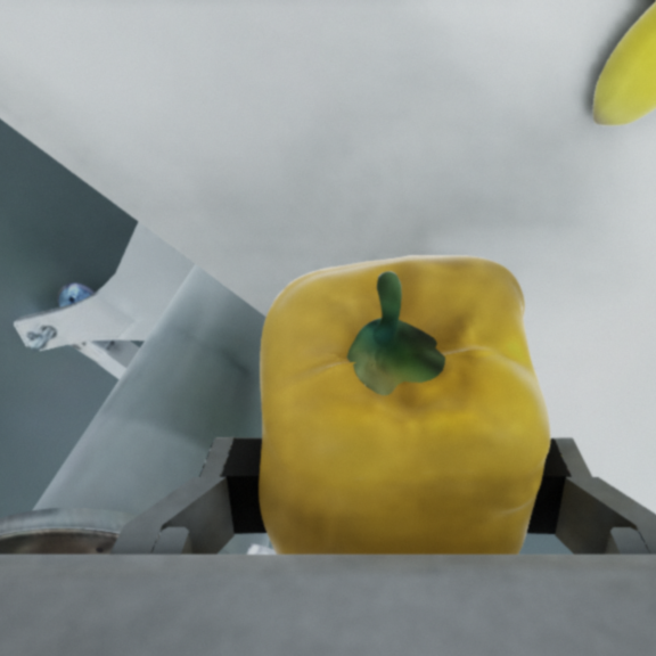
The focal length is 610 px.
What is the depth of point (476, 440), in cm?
11.6
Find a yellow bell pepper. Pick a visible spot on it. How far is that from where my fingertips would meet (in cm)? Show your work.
Where the fingertips would meet: at (392, 455), depth ≈ 16.0 cm
Yellow bell pepper: at (396, 395), depth ≈ 12.6 cm
Ahead = object depth − fingertip depth = 12.6 − 16.0 = -3.4 cm
Right of the fingertips ≈ 0.0 cm
Down from the fingertips ≈ -2.0 cm
Straight-line distance = √(ahead² + right² + down²) = √((-3.4)² + 0.0² + (-2.0)²) = 3.9 cm
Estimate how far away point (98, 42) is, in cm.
22.6
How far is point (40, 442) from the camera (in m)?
1.256
